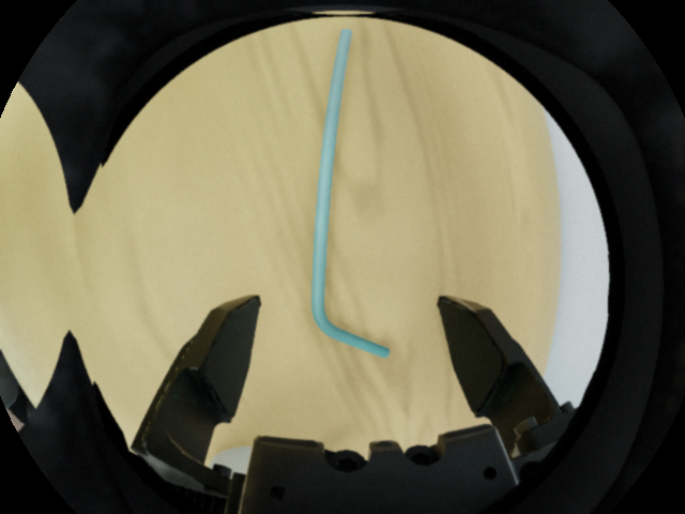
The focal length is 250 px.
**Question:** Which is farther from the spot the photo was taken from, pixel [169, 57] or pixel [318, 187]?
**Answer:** Pixel [318, 187].

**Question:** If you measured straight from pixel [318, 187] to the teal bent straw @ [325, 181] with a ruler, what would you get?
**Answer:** 0.5 cm.

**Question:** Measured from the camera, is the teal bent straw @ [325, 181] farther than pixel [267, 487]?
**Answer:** Yes.

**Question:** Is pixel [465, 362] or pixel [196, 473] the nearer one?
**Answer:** Pixel [196, 473].

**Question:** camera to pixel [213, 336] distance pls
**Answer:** 6.4 cm.

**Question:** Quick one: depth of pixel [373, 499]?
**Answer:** 1.9 cm.

